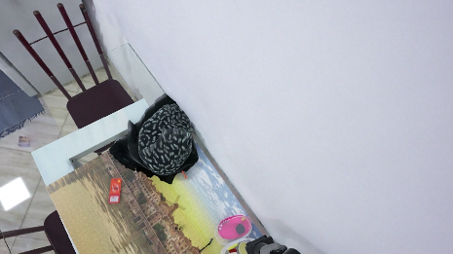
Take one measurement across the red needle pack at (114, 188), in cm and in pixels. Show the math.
Actual size ~ 9.5 cm
Opposite edges: (113, 203), (116, 178)
Apparent size = sqrt((116 - 113)**2 + (203 - 178)**2) = 25 px
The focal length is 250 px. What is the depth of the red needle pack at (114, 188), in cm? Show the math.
Distance from the camera = focal length * actual size / apparent size = 250 * 9.5 / 25 = 95.0 cm
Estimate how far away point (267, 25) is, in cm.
43.9
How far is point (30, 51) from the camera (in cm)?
105.4
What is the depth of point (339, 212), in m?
0.549
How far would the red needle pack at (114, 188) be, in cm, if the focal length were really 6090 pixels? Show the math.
Distance from the camera = focal length * actual size / apparent size = 6090 * 9.5 / 25 = 2314.2 cm
